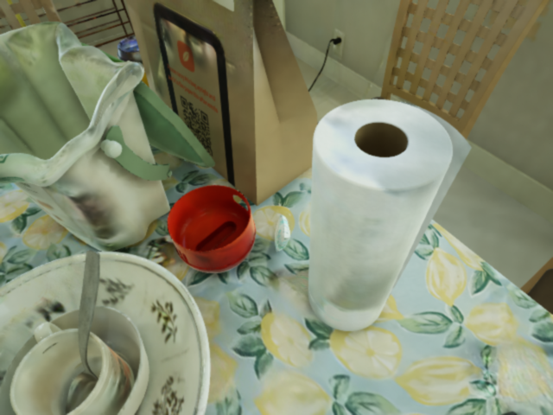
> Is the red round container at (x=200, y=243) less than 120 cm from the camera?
yes
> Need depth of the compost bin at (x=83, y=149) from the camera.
36.6 cm
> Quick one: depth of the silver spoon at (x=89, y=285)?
32.9 cm
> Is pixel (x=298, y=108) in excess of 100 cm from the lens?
no
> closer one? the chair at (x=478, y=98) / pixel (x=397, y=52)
the chair at (x=478, y=98)
